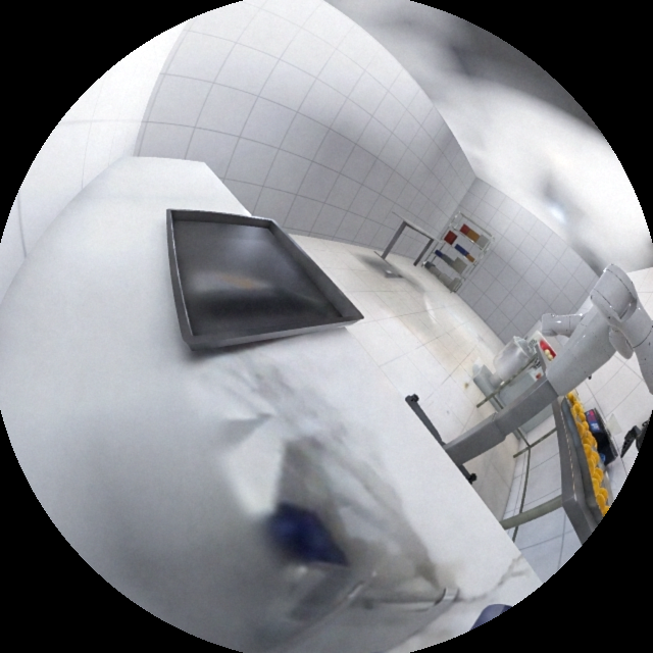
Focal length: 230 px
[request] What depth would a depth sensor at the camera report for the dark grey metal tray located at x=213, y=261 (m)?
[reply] 0.408 m
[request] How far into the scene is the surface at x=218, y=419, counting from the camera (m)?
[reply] 0.215 m
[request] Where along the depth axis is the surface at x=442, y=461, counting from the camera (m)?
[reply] 0.297 m
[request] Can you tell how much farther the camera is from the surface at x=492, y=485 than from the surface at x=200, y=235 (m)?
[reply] 0.787 m
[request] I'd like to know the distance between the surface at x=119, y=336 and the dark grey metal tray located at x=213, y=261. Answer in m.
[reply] 0.245 m
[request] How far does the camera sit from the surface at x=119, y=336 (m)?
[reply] 0.211 m
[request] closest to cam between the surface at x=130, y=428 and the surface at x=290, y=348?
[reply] the surface at x=130, y=428
